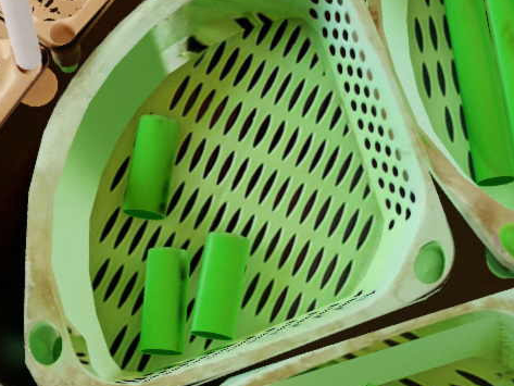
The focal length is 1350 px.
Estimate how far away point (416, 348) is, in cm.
94.4
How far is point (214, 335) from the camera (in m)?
0.98
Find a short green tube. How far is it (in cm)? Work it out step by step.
Pixel: (217, 265)
Edges: (211, 339), (228, 232)
Size in the image = √((228 − 211)² + (339 − 232)²) = 108 px
Actual size ≈ 7.8 cm
Depth = focal length × actual size / size in the image = 1350 × 7.8 / 108 = 97.5 cm
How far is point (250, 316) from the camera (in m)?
0.98
